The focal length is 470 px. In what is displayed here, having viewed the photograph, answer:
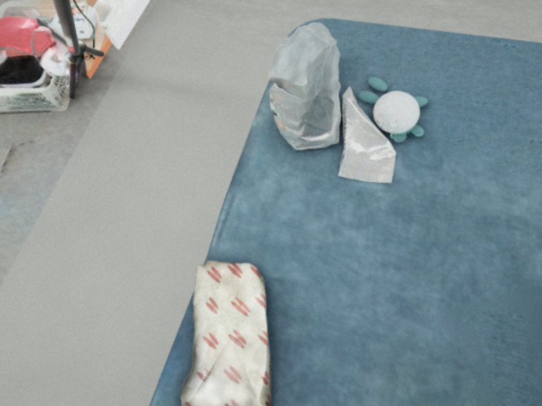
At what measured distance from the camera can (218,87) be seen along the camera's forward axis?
166.0 cm

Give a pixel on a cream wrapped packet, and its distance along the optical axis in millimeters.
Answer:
[223,292], 524 millimeters

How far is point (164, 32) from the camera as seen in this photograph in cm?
181.3

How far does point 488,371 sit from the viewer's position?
0.476 metres

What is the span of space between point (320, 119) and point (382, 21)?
1.336m

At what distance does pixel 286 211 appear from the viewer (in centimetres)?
58.1

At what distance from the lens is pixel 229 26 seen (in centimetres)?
179.3

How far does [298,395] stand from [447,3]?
1681mm

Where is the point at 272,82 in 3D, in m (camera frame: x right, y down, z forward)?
(0.001, -0.137, 0.533)

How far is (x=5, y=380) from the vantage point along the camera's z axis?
4.141 ft

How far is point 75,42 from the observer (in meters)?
1.281

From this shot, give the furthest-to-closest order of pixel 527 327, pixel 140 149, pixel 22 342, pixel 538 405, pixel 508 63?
pixel 140 149 → pixel 22 342 → pixel 508 63 → pixel 527 327 → pixel 538 405

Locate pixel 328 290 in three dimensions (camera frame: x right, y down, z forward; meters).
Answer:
(0.065, 0.098, 0.531)

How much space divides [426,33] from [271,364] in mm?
516

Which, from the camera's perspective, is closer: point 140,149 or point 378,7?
point 140,149

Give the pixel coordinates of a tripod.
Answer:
[61,9]

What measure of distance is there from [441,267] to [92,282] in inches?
43.64

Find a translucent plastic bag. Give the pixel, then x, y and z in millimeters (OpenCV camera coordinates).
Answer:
(315, 53), at (47, -160, 504)

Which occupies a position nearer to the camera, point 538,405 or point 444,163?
point 538,405

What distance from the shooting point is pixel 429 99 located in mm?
637
